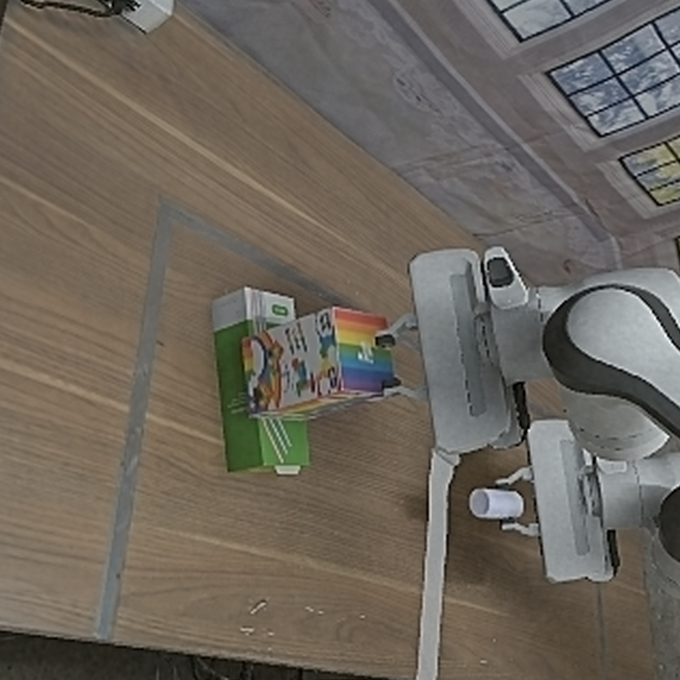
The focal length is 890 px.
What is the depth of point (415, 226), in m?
1.389
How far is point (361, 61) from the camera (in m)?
1.137
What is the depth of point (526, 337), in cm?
81.3
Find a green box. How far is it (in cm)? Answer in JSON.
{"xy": [239, 318], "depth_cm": 96.9}
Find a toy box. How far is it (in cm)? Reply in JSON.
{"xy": [348, 370], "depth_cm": 86.4}
